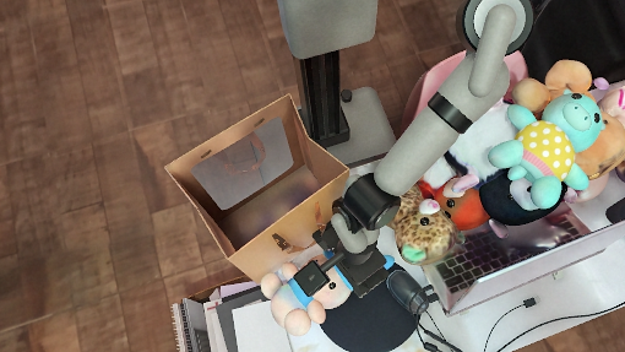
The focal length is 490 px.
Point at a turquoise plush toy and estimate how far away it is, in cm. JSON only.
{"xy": [528, 158], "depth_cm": 75.4}
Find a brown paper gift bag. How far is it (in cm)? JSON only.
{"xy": [239, 164], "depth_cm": 83.4}
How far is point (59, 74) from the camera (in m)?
1.892
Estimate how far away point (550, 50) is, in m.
1.709
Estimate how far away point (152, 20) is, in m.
2.005
